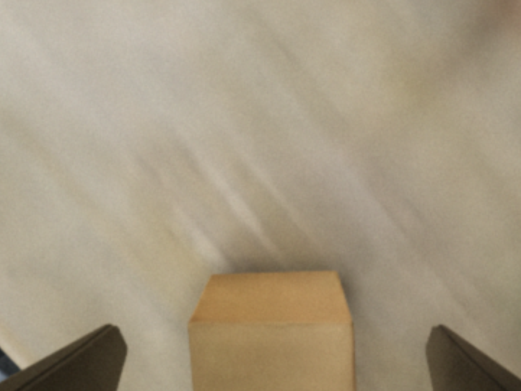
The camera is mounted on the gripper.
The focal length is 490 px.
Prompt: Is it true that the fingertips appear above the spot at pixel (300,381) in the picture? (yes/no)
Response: yes

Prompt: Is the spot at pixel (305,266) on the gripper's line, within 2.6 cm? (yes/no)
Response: yes

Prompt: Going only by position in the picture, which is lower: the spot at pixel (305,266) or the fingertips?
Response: the fingertips

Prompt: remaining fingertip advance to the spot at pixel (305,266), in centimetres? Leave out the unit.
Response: 2.8

